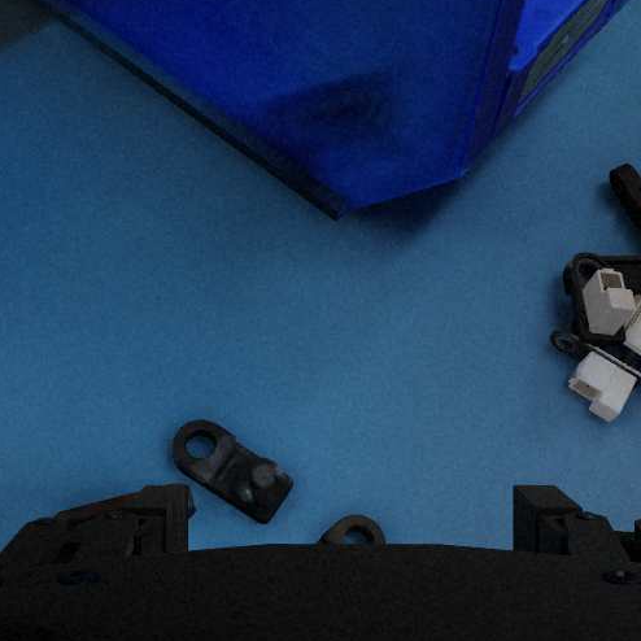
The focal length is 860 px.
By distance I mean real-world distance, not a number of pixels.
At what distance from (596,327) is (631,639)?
0.971 feet

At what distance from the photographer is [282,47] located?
1.162 ft

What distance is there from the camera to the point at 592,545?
0.12 m

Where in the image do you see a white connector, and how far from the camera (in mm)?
(602, 313), 351 mm

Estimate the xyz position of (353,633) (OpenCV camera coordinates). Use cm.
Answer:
(0.3, 2.9, 7.8)

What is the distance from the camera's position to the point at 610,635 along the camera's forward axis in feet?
0.25

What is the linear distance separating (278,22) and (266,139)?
66mm

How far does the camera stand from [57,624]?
8.1 centimetres

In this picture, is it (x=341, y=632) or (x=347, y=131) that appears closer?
(x=341, y=632)

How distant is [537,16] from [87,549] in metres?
0.29

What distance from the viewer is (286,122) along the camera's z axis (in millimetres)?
384

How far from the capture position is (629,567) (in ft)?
0.32

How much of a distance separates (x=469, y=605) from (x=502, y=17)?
242 mm

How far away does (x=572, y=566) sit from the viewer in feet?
0.32

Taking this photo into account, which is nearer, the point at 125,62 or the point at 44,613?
the point at 44,613

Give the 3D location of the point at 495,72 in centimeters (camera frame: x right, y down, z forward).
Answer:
(6.3, -8.9, 30.6)

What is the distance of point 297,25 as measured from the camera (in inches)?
13.42

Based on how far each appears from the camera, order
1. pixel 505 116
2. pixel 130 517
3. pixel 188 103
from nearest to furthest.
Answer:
pixel 130 517, pixel 505 116, pixel 188 103
